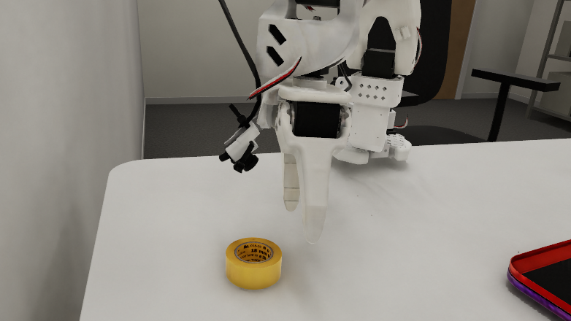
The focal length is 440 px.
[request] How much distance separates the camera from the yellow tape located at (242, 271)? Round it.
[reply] ~30 cm.
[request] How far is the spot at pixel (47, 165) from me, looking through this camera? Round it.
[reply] ~40 cm.
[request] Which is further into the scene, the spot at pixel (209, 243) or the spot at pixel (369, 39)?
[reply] The spot at pixel (369, 39).
